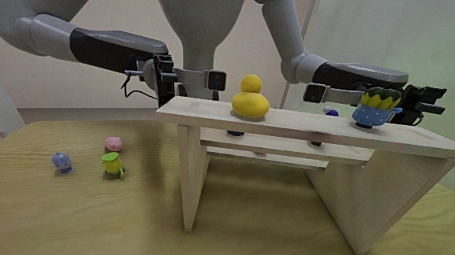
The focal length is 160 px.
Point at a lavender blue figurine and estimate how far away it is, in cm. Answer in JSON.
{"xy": [60, 162], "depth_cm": 28.1}
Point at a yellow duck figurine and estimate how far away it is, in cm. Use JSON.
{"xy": [259, 108], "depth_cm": 14.1}
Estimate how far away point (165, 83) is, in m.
0.24
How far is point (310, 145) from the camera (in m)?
0.25
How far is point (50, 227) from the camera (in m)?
0.21
